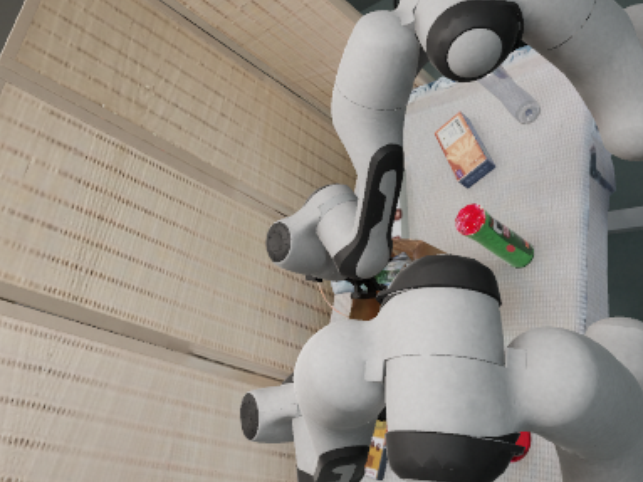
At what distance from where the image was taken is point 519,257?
4.247 ft

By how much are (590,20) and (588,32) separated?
15mm

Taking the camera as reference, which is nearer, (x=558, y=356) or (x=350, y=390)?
(x=558, y=356)

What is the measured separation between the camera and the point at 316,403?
610mm

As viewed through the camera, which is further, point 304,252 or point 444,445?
point 304,252

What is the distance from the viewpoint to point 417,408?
0.517 meters

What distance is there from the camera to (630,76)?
810 millimetres

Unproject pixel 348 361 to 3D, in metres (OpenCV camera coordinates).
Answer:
(0.027, 0.115, 0.580)

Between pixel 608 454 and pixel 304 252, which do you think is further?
pixel 304 252

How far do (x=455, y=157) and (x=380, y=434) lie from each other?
708 mm

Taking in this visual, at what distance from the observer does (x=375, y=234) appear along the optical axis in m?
0.938

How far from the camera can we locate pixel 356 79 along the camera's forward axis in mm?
809

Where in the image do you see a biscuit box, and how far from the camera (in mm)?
(459, 155), 1531 mm

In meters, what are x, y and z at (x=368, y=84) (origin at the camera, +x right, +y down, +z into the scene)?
(0.065, -0.211, 0.805)

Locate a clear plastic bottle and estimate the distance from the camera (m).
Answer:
(529, 110), 1.427 m

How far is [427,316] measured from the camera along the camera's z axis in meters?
0.543

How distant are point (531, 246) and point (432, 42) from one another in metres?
0.718

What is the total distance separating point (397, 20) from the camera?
0.781m

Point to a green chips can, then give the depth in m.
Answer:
(479,219), 1.201 m

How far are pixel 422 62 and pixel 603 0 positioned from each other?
0.243 metres
